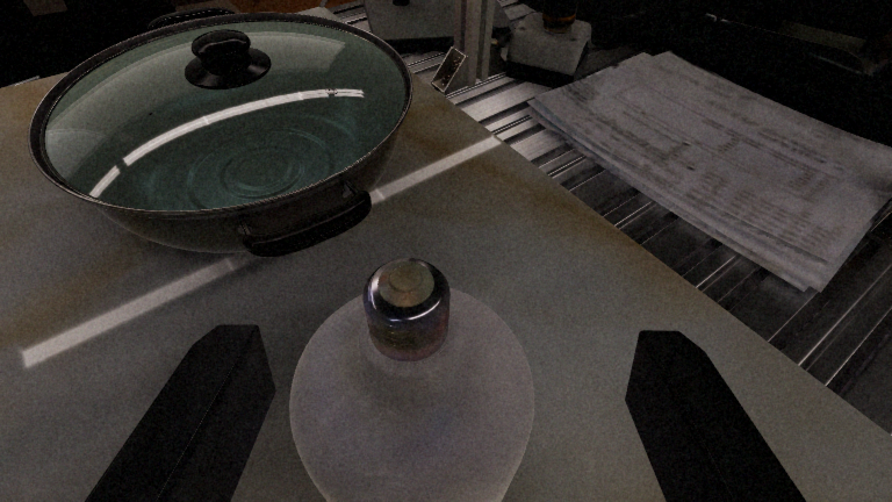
Query: Test item: indicate whether the surface at (798, 332) is located left or right of the gripper.
Result: right
Query: With 40 cm more along my pointing direction, would I still be short of the surface at (798, 332)?
Result: No.
Query: What side-to-side motion aligns the claw with the pot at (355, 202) in centimeters?
Result: 5.6 left
